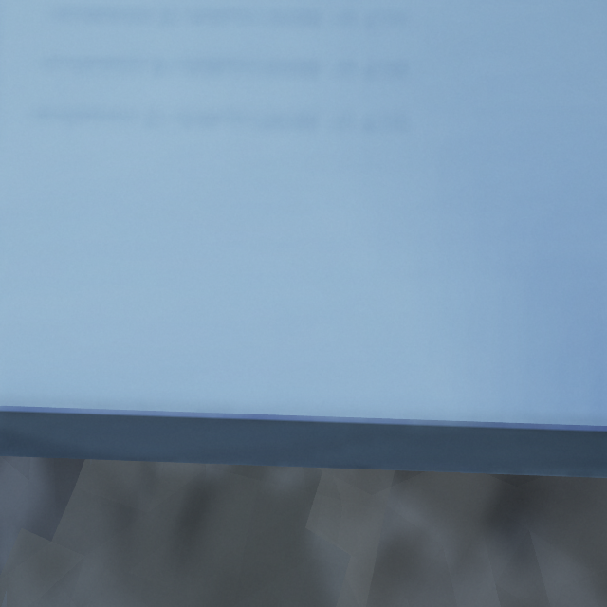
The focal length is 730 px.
<question>Would you say the spot at pixel 484,353 sits under 40 mm away from the camera?</question>
<answer>no</answer>
<question>What's the distance to the spot at pixel 194,77 from the camera position?</question>
<answer>81 mm</answer>
<question>camera to the spot at pixel 397,270 distance pls</question>
<answer>72 mm</answer>
<question>From the spot at pixel 194,77, how far is the spot at pixel 590,45?</question>
<answer>44 mm</answer>
<question>Please report the distance between the lens and the spot at pixel 594,417.</question>
<answer>66 mm</answer>
<question>What depth would a depth sensor at the camera report for the spot at pixel 394,167?</question>
<answer>76 mm</answer>
